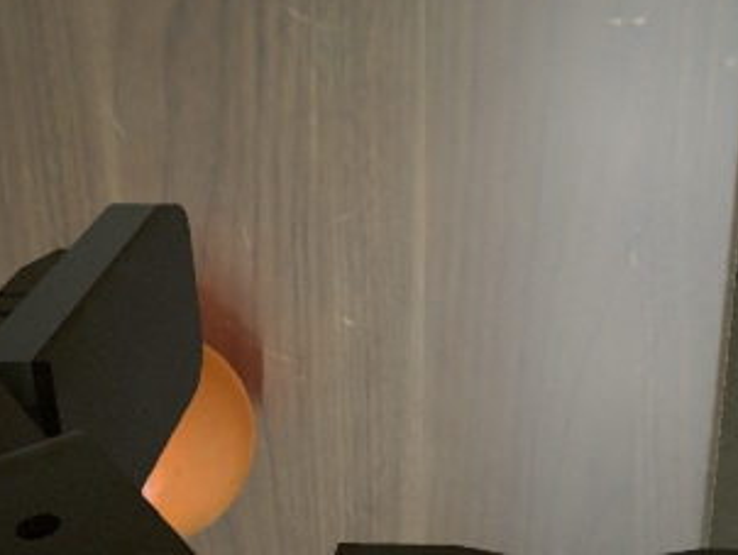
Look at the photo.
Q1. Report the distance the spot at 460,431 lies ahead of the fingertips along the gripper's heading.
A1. 298 millimeters

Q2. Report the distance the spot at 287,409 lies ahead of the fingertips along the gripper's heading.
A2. 299 millimeters

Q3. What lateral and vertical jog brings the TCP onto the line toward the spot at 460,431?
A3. left: 51 millimeters / down: 206 millimeters

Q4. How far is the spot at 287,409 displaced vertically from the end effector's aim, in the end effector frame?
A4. down: 198 millimeters

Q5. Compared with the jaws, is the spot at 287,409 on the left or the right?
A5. left

